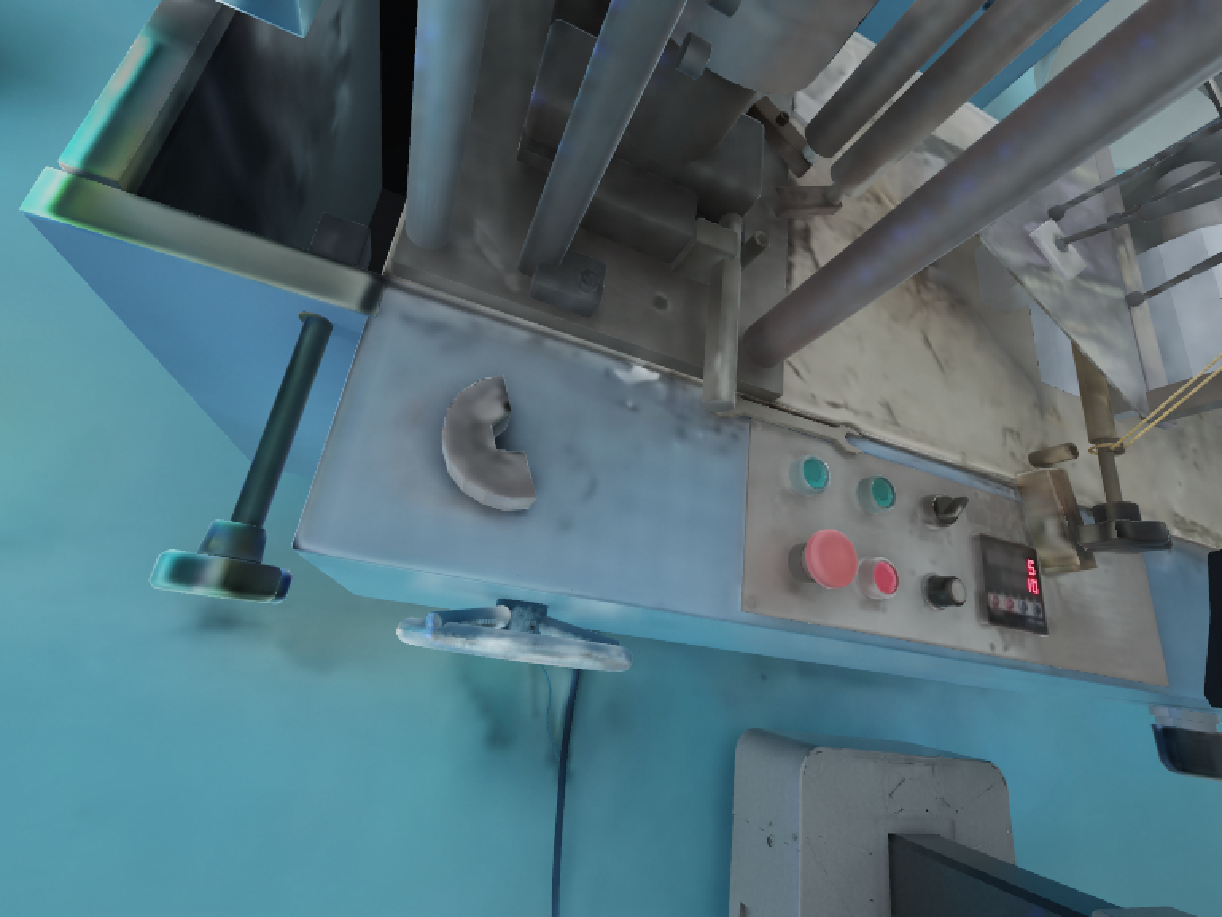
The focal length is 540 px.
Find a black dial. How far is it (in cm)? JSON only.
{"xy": [933, 589], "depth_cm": 41.8}
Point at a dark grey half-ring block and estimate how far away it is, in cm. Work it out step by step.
Position in the image: (498, 481)
Opposite edges: (466, 388), (499, 509)
Size in pixels = sqrt((499 - 466)^2 + (509 - 388)^2) = 125 px
Physical size ≈ 7.0 cm
Depth = focal length * physical size / size in pixels = 540 * 7.0 / 125 = 30.2 cm
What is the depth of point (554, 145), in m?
0.357
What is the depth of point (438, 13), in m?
0.199
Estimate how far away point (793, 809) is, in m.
0.885
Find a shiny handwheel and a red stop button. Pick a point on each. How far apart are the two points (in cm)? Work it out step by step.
Shiny handwheel: pixel (487, 634), depth ≈ 34.3 cm
Red stop button: pixel (836, 553), depth ≈ 35.8 cm
Gap across the image ≈ 23.5 cm
Depth gap = 35.8 - 34.3 = 1.5 cm
Straight-line distance = sqrt(gap across the image^2 + depth gap^2) = sqrt(23.5^2 + 1.5^2) = 23.5 cm
